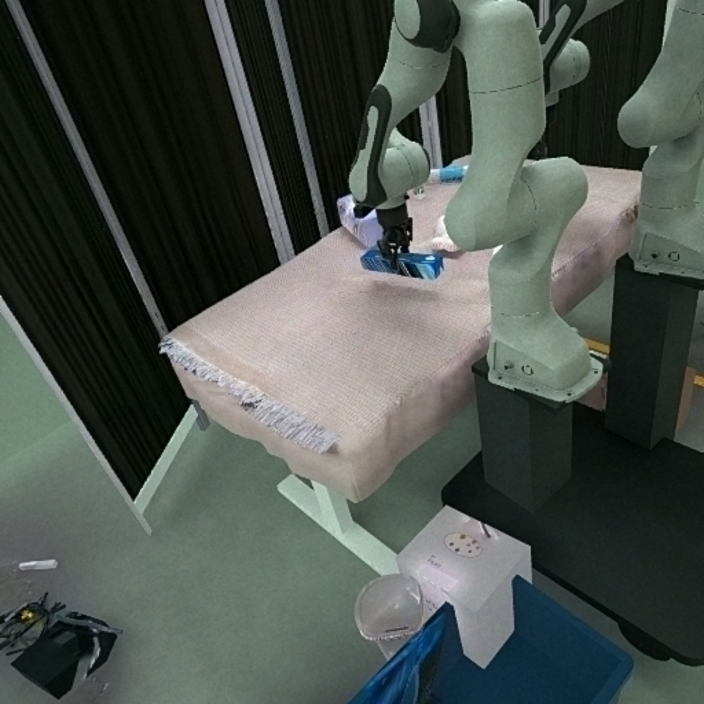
Input: Who's farther from the camera here, the surface at (432, 70) or the surface at (488, 435)?
Output: The surface at (488, 435).
Input: Who's farther from the camera here, the surface at (624, 341) or the surface at (561, 458)?
Output: The surface at (624, 341).
Input: Looking at this photo, what's the depth of the blue long box near (415, 264)?
Output: 1.41 metres.
Input: Guess how far the surface at (689, 510) is from the lens.
Output: 1.46 metres.
Input: how far away is the surface at (560, 87) from the camera in this shot
Output: 1.37 metres.
Input: Estimate the distance between the camera and the surface at (402, 206).
Output: 1.35 metres.
